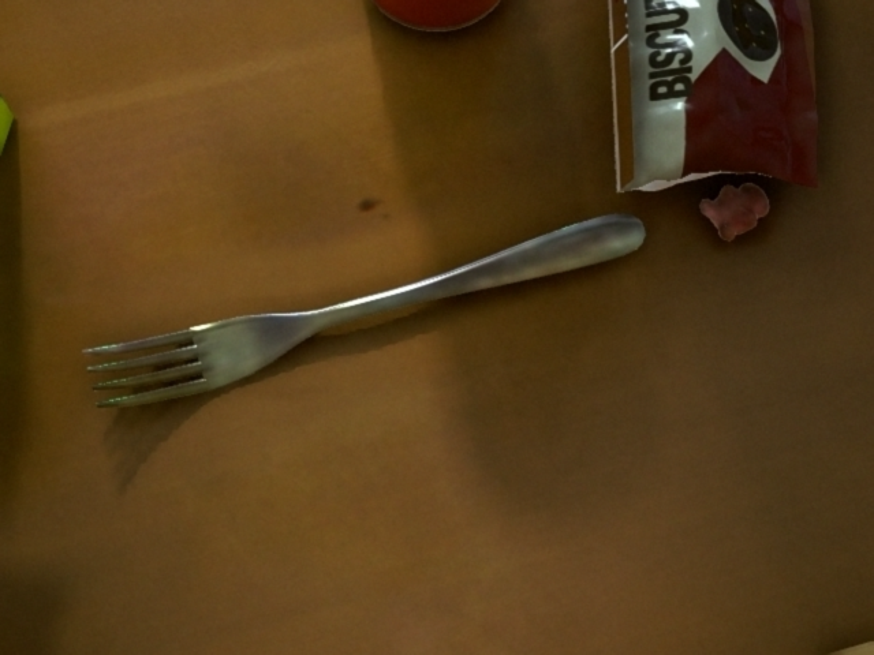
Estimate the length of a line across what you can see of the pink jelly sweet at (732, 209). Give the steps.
Physical size ~ 1.9 cm
Endpoints: (712, 223), (763, 191)
Size in pixels = sqrt((763 - 712)**2 + (223 - 191)**2) = 60 px
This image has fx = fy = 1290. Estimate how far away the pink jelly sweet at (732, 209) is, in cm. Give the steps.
Depth = focal length * physical size / size in pixels = 1290 * 1.9 / 60 = 40.9 cm
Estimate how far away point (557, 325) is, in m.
0.404
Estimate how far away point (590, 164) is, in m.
0.419
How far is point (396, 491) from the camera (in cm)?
38.9
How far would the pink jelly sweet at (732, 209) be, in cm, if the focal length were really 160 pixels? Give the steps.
Depth = focal length * physical size / size in pixels = 160 * 1.9 / 60 = 5.1 cm
